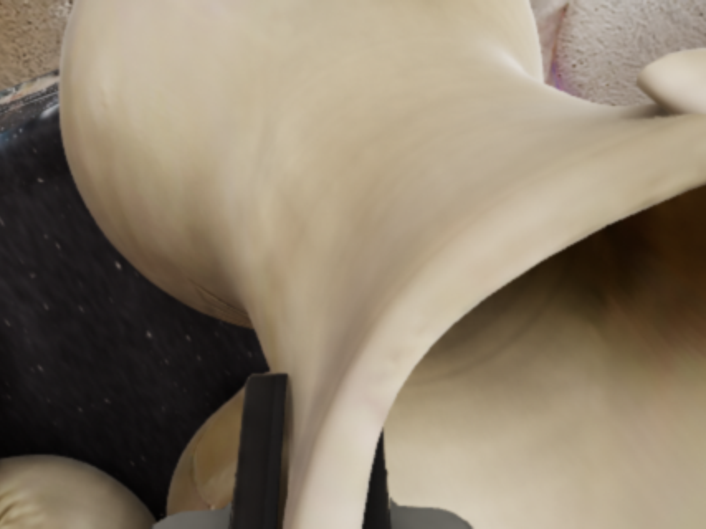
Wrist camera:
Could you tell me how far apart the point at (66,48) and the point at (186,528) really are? approx. 16.7 centimetres
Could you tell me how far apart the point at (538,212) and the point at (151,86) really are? approx. 13.9 centimetres
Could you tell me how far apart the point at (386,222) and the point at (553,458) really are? approx. 9.7 centimetres
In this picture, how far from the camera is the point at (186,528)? approx. 10.1 centimetres
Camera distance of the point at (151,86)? approx. 19.1 centimetres
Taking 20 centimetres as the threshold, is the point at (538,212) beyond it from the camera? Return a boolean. false
